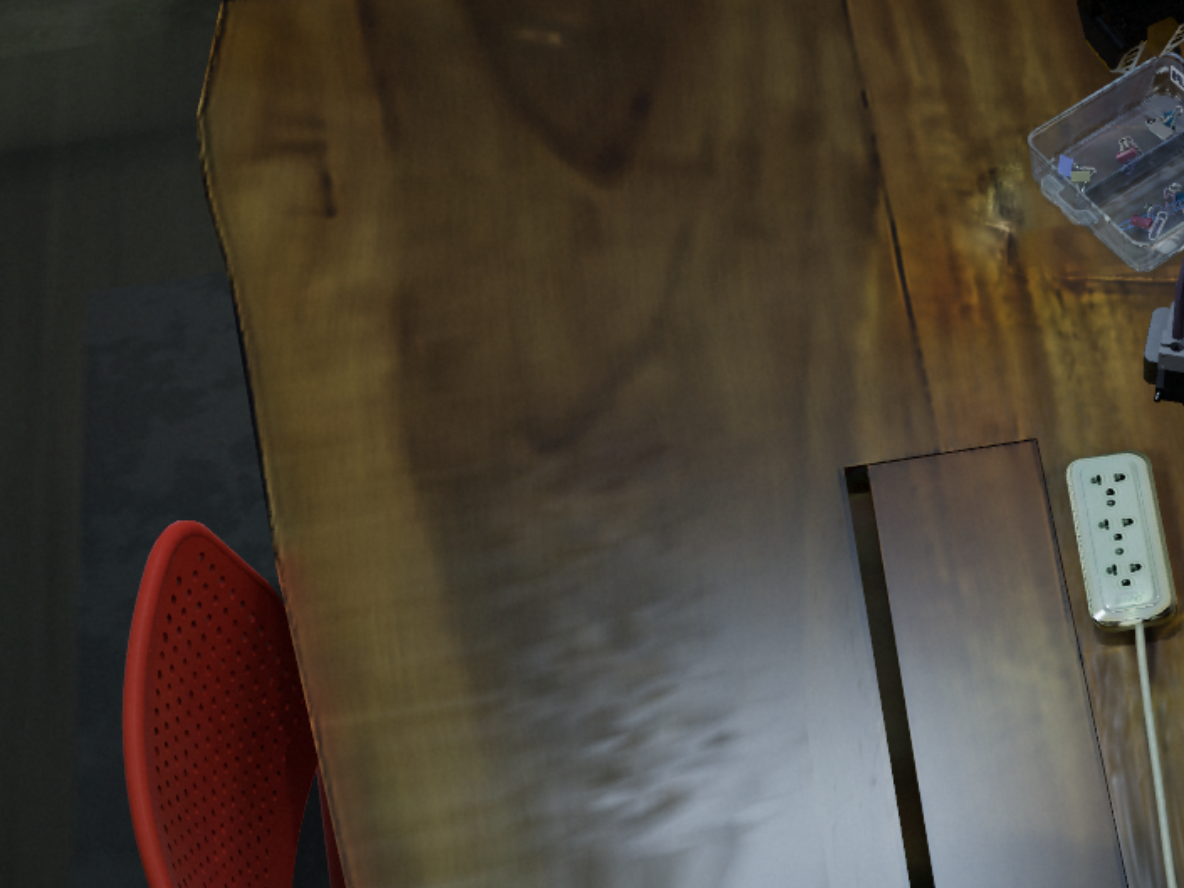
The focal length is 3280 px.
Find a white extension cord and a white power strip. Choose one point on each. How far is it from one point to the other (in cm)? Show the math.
White extension cord: at (1139, 637), depth ≈ 229.2 cm
White power strip: at (1115, 583), depth ≈ 231.2 cm
Gap in the image plane ≈ 4.0 cm
Depth gap = 231.2 - 229.2 = 2.0 cm
Total distance = √(gap in the image plane² + depth gap²) = √(4.0² + 2.0²) = 4.5 cm
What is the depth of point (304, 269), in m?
2.58
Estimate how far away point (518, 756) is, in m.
2.29
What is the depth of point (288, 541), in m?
2.42
